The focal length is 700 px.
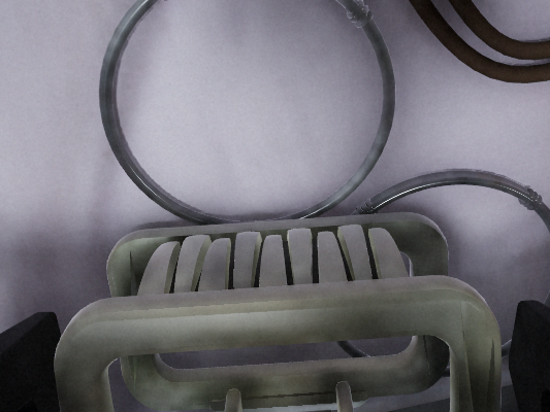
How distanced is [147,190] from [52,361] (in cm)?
3.1

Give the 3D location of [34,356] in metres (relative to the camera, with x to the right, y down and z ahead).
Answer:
(-0.036, 0.023, 0.104)

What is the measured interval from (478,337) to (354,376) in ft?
0.119

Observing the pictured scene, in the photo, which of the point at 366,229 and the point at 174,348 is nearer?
the point at 174,348

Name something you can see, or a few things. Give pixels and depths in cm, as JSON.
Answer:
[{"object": "silver bangle", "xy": [106, 86], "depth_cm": 10.5}]

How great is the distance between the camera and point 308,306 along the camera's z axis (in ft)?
0.289

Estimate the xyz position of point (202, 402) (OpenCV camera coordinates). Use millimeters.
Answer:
(-13, 34, 121)

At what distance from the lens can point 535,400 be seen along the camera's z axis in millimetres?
106

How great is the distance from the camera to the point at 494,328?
89mm

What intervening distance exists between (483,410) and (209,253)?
44mm

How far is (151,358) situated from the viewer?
12.2 centimetres

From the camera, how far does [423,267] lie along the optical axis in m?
0.118

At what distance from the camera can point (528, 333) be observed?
0.108 metres

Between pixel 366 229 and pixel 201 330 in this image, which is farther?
pixel 366 229

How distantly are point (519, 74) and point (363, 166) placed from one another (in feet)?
0.091

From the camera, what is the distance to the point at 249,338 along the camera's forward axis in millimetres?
88

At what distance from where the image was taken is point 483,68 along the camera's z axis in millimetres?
105
